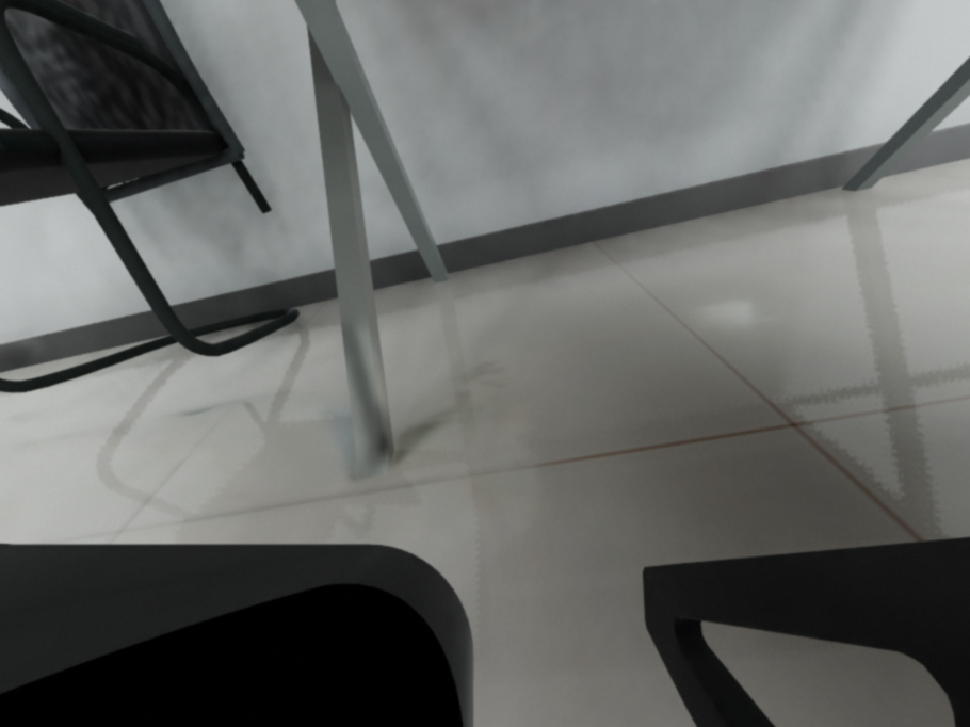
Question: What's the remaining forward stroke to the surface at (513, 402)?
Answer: 40.1 cm along the approach axis.

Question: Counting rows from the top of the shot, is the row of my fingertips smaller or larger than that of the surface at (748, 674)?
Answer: The row number is smaller for the fingertips.

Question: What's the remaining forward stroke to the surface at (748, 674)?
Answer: 15.0 cm along the approach axis.

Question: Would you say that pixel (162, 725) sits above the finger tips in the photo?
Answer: No.

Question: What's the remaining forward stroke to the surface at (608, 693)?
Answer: 15.8 cm along the approach axis.

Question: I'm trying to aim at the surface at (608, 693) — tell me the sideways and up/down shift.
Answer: Approximately 8.5 cm to the right and 12.7 cm down.

